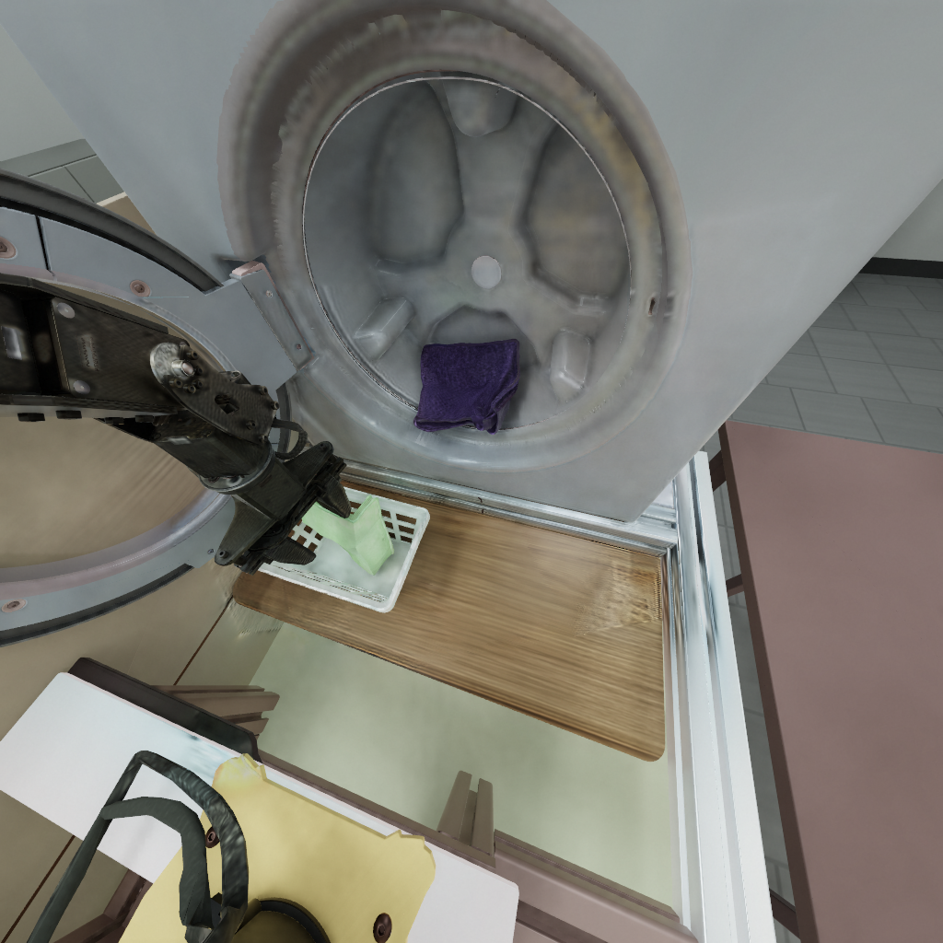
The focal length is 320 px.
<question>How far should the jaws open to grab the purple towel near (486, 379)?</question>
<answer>0.097 meters.</answer>
